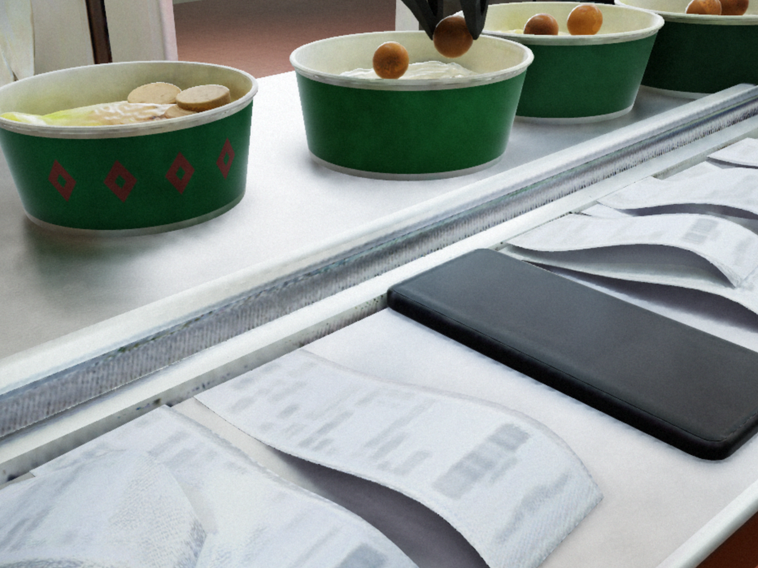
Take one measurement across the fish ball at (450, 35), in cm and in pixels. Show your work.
Real size ~ 2.6 cm
Edges: (443, 18), (459, 56)
Size in pixels = sqrt((459 - 443)**2 + (56 - 18)**2) = 41 px
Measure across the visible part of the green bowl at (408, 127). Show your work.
Real size ~ 14.1 cm
Edges: (301, 106), (517, 106)
Size in pixels = 517 - 301 = 216 px
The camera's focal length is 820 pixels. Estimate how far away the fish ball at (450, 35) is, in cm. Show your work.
Distance = focal length * real size / size in pixels = 820 * 2.6 / 41 = 52.0 cm
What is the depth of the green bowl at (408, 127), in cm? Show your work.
Distance = focal length * real size / size in pixels = 820 * 14.1 / 216 = 53.5 cm
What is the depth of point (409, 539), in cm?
25.5
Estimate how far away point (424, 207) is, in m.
0.441
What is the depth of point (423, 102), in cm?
49.8
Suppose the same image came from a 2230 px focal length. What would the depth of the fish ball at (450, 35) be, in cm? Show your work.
Distance = focal length * real size / size in pixels = 2230 * 2.6 / 41 = 141.4 cm
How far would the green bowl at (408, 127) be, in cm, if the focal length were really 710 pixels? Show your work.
Distance = focal length * real size / size in pixels = 710 * 14.1 / 216 = 46.3 cm
